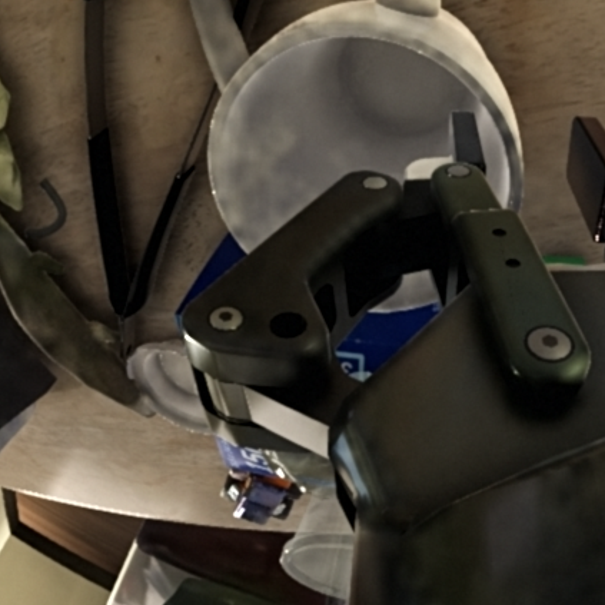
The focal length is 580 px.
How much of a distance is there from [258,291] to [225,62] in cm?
17.0

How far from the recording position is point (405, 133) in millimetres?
252

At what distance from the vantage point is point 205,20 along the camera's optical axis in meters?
0.221

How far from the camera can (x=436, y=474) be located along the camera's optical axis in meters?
0.067

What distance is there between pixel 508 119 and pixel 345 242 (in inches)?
2.50

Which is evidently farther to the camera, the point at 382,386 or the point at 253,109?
the point at 253,109

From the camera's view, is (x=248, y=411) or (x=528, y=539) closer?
(x=528, y=539)

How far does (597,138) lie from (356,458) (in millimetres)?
111

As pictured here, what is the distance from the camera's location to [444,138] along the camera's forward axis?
0.788ft

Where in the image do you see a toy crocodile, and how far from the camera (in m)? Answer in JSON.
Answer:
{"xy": [33, 315], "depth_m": 0.372}

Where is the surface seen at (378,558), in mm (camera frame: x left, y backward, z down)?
(-6, -56, 27)

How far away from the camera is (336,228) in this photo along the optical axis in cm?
10.5

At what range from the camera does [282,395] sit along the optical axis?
0.286 feet

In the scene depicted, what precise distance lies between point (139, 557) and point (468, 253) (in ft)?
3.826

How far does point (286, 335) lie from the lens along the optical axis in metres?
0.091

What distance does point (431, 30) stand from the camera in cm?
13.4

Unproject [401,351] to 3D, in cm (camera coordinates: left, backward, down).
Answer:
(-1.4, -8.5, 0.7)

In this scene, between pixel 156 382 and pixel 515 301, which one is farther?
pixel 156 382
